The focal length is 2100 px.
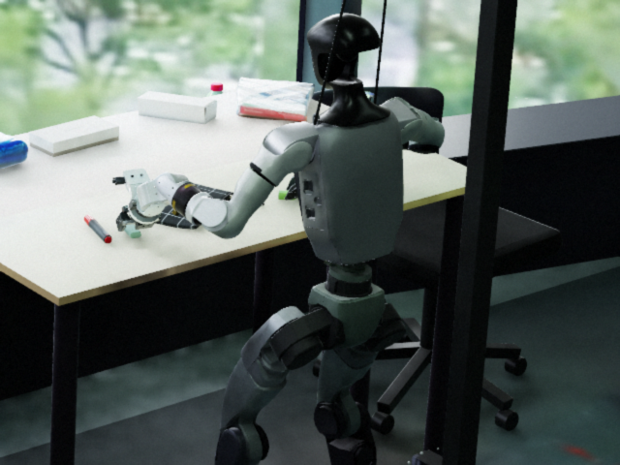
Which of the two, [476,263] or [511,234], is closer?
[476,263]

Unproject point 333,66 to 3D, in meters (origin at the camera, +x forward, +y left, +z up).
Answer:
(4.093, -0.046, 0.324)

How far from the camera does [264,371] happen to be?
418.8 centimetres

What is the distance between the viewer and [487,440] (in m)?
5.195

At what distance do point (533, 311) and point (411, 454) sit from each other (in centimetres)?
95.9

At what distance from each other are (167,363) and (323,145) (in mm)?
1649

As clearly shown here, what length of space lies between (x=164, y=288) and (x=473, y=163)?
2407 millimetres

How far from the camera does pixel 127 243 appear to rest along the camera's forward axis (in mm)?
4230

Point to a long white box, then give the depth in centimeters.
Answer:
(199, 115), 490.4 centimeters

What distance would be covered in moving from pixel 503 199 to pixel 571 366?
64.9cm

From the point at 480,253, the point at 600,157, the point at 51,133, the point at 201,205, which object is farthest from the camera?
the point at 600,157

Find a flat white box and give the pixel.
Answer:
[47, 141]

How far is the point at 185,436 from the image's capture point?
16.847 feet

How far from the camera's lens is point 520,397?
17.785 feet

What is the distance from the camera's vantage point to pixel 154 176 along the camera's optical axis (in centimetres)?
458.2

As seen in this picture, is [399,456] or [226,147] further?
[399,456]

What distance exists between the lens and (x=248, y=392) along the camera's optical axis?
4.223m

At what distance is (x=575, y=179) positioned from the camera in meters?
6.143

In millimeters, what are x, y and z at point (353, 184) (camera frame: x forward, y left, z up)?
(4022, -83, 92)
